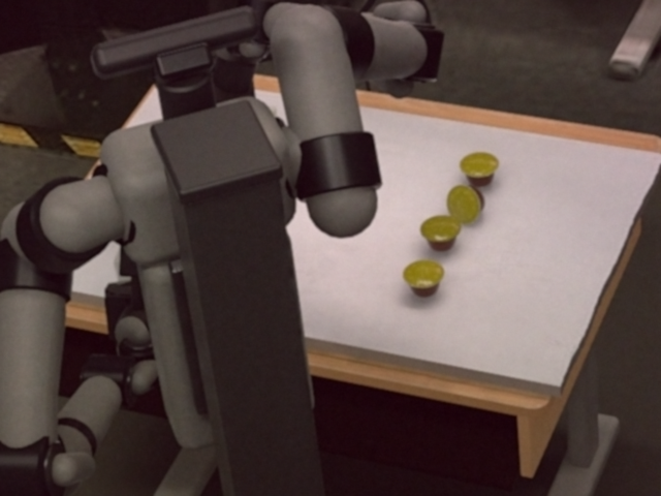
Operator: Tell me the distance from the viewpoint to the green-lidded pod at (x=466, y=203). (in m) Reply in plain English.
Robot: The camera is 3.19 m from the green-lidded pod at (x=466, y=203).
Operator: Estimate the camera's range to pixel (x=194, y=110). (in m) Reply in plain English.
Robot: About 2.43 m from the camera.
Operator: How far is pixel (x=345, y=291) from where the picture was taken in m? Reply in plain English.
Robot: 3.12 m from the camera.
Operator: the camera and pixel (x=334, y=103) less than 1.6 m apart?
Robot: No
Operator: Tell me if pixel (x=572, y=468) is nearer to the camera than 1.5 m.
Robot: No
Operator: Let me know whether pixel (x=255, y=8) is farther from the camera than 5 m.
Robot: No
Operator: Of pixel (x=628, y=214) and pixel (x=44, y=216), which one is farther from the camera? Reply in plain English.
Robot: Pixel (x=628, y=214) is further.
